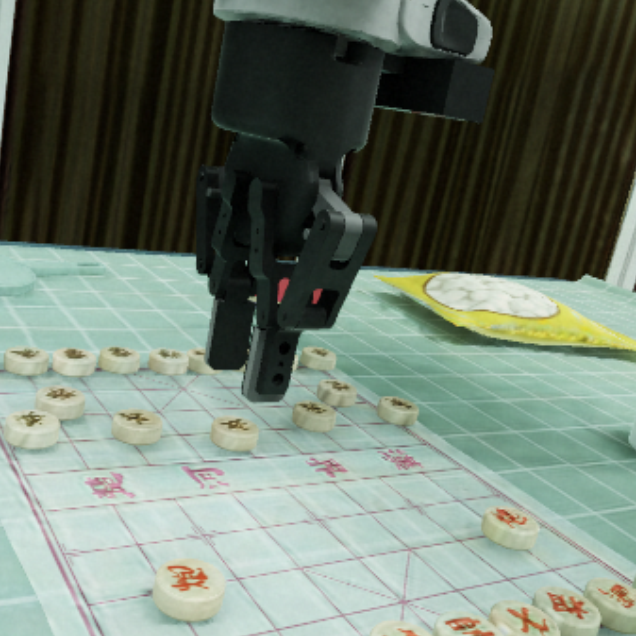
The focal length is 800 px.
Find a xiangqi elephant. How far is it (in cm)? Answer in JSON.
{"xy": [584, 618], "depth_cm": 30.2}
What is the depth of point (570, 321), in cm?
75.2
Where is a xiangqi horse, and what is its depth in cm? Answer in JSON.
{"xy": [604, 597], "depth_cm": 31.9}
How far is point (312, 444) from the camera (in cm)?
44.0
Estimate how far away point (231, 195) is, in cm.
38.6
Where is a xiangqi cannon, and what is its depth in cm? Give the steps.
Location: (172, 587)
Endpoints: (154, 583), (224, 597)
Size in the image = sqrt((224 - 154)^2 + (597 - 583)^2) = 71 px
True size ≈ 2.4 cm
Depth = focal length * true size / size in the image = 800 * 2.4 / 71 = 27.0 cm
